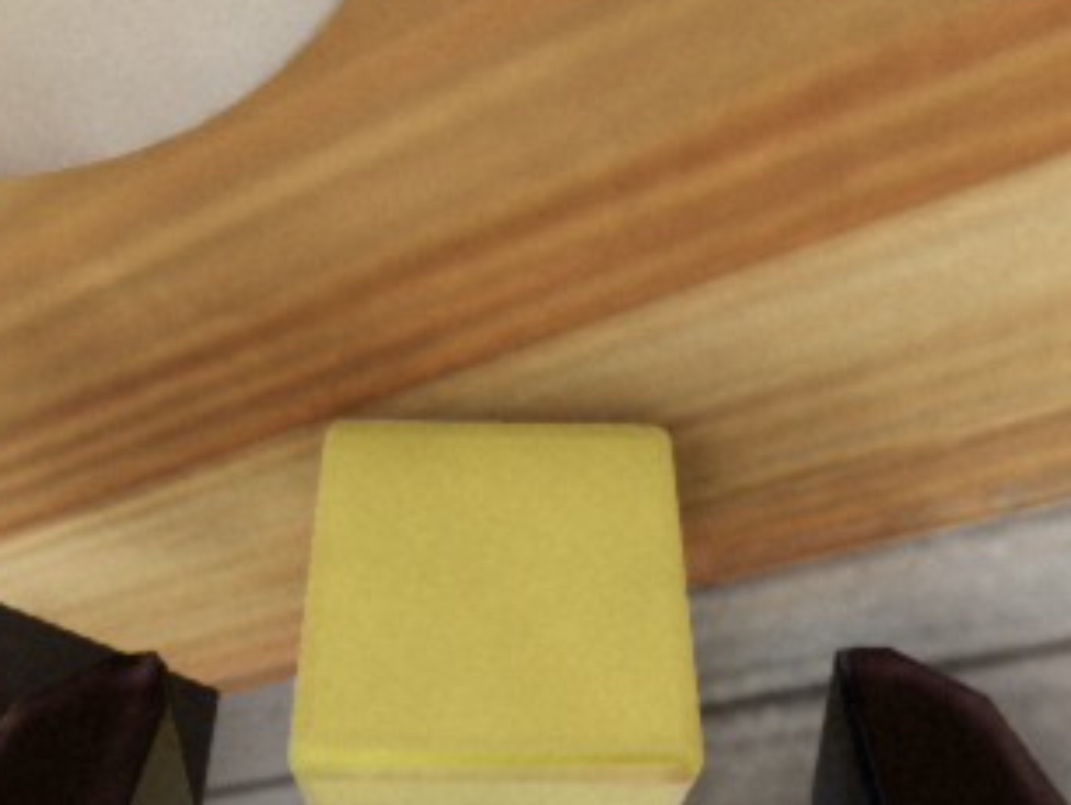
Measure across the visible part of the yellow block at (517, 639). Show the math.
Real size ≈ 3.0 cm
Opposite edges: (301, 636), (692, 642)
Apparent size = √((692 - 301)² + (642 - 636)²) = 391 px
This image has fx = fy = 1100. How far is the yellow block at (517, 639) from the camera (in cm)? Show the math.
Depth = focal length · real size / apparent size = 1100 · 3.0 / 391 = 8.4 cm
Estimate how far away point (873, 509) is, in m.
0.110
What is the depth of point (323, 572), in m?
0.086
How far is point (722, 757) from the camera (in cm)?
11.3
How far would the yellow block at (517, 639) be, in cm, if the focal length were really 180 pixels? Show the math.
Depth = focal length · real size / apparent size = 180 · 3.0 / 391 = 1.4 cm
